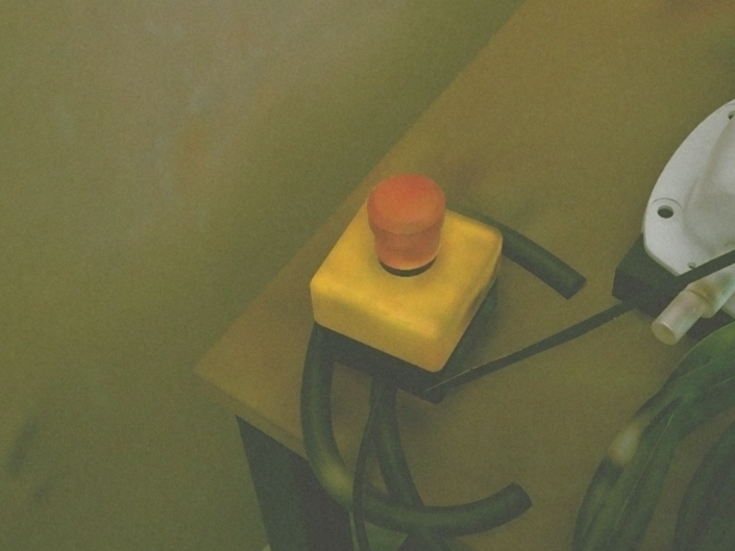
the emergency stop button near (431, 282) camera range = 65.4cm
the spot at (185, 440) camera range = 101.5cm
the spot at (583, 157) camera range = 78.2cm
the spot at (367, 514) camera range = 64.9cm
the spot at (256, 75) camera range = 84.1cm
